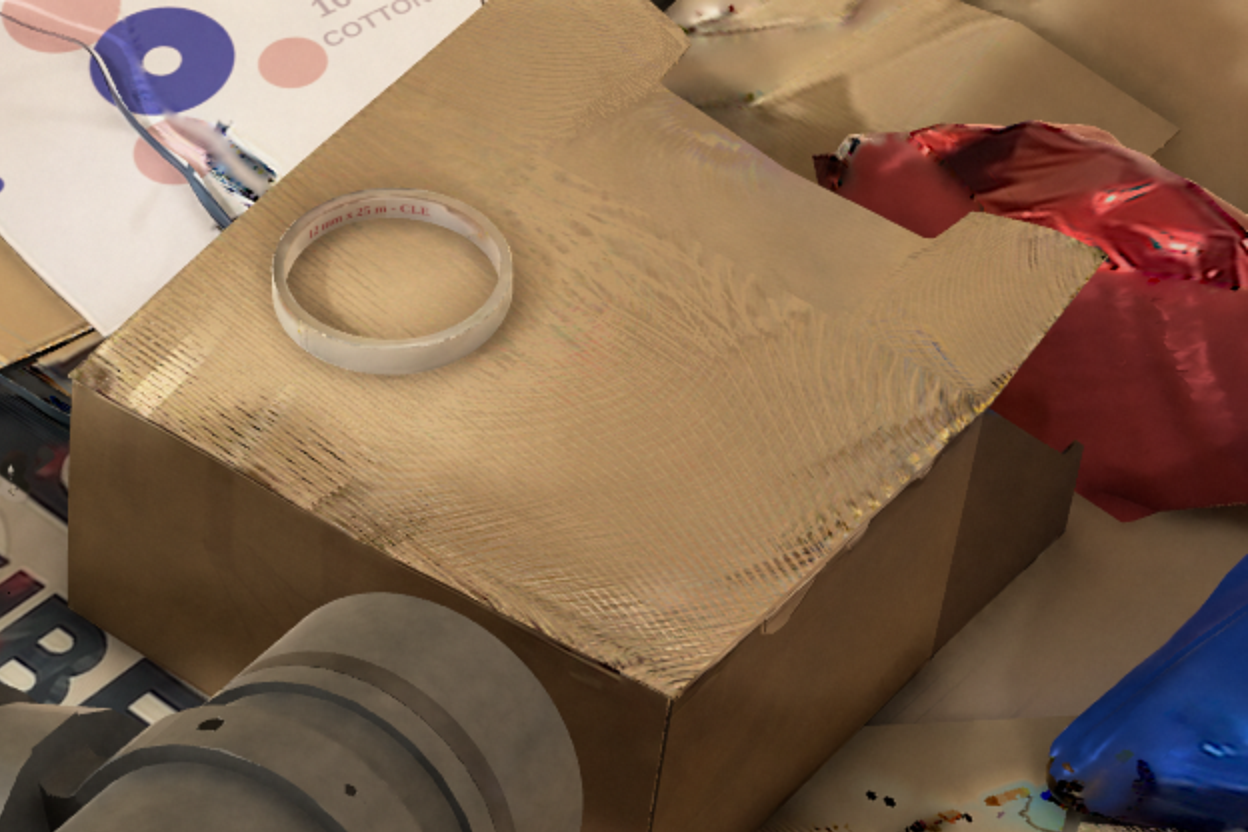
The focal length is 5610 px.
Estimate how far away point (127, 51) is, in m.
2.21
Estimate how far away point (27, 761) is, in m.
1.09
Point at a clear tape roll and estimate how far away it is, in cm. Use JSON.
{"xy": [437, 355], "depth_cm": 194.0}
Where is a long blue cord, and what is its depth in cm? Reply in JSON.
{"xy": [131, 119], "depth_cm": 218.5}
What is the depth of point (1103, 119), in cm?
223.8
